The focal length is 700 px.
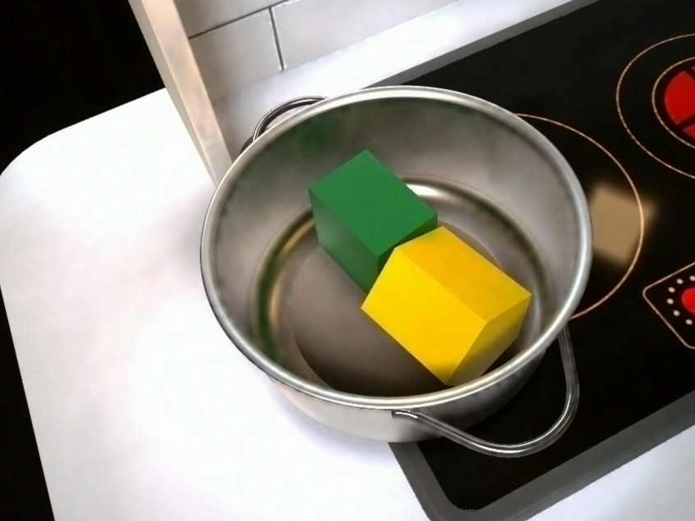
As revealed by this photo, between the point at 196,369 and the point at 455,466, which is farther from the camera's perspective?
the point at 196,369

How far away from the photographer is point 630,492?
0.221 meters

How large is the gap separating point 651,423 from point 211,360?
0.155 meters

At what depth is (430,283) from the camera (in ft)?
0.716

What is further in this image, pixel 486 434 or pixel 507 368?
pixel 486 434

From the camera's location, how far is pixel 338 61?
0.345m

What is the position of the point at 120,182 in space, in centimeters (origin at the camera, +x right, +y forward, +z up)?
(-10.2, 31.7, 3.5)

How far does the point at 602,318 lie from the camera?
251mm

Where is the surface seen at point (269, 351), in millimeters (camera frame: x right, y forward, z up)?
(-28, 255, -33)

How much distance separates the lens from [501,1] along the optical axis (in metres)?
0.356

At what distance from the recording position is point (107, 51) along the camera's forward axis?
44.18 inches

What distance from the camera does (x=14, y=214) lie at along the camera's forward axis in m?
0.313

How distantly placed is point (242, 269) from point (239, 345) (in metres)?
0.056

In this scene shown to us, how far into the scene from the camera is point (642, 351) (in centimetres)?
24.2

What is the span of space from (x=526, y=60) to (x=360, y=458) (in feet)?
0.655

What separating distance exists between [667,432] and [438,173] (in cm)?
12.5
